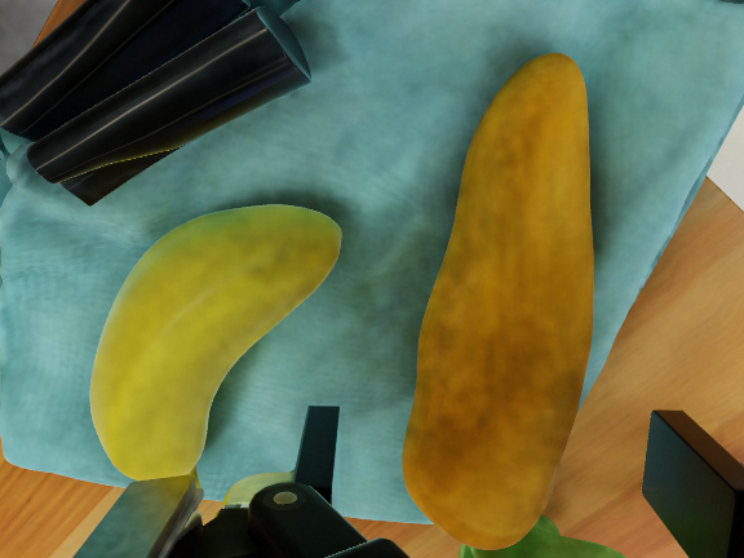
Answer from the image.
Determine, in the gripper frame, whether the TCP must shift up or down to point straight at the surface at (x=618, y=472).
down

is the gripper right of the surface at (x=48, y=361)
Yes

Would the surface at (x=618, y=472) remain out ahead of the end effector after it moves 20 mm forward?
Yes

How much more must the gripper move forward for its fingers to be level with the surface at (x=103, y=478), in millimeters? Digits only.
9

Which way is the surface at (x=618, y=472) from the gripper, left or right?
right

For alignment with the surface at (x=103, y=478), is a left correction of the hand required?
Yes

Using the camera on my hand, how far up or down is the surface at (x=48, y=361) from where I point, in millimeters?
up 13

